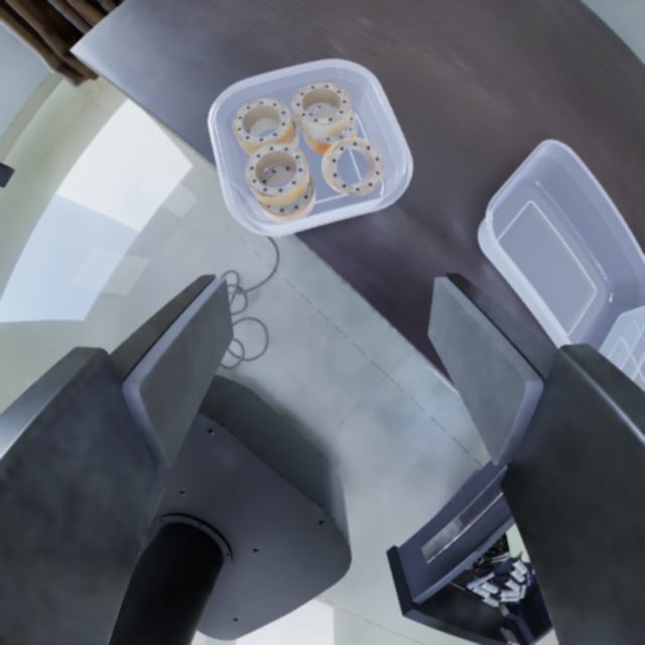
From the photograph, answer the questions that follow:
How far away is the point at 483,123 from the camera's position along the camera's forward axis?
232mm

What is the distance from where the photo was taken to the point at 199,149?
234 mm

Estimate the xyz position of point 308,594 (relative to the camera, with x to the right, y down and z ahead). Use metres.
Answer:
(-0.031, 0.611, 0.577)

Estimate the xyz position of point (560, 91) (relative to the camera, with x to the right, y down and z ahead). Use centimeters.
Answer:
(25.4, -24.7, 23.0)

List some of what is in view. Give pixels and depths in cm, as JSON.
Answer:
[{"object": "beige tape roll", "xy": [242, 120], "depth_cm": 19.6}, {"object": "clear container", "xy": [592, 296], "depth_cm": 23.5}]

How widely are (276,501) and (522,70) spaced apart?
750 millimetres

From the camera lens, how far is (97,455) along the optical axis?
33 mm

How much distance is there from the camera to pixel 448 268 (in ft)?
0.776

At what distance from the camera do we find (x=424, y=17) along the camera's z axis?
228 mm

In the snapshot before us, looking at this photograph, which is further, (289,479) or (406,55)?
(289,479)

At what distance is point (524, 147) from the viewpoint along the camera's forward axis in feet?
0.764

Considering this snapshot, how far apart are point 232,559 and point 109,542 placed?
74.1 centimetres

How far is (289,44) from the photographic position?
0.231 m

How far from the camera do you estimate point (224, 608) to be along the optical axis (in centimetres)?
58.0

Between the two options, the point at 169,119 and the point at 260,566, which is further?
the point at 260,566

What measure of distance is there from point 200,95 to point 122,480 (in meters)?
0.306

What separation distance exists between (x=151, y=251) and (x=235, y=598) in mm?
1014

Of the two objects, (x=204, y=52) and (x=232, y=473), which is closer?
(x=204, y=52)
